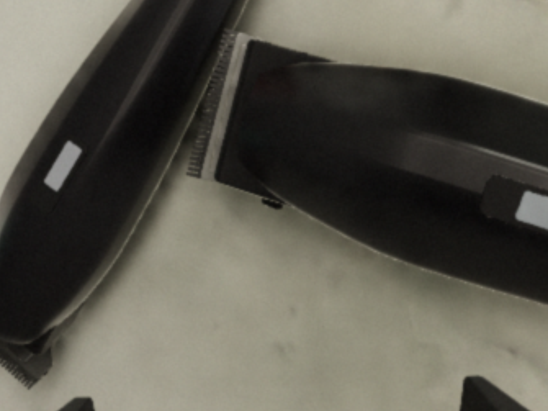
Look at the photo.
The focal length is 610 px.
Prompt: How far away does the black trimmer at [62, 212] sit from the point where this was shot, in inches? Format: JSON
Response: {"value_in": 7}

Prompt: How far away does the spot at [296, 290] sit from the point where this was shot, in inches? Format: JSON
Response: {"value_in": 8}

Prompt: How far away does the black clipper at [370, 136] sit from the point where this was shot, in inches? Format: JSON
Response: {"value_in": 6}

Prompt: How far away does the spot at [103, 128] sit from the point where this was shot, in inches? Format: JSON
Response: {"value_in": 7}

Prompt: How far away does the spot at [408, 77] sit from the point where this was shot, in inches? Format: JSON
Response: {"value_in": 6}

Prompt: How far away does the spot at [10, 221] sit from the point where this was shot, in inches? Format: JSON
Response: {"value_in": 7}

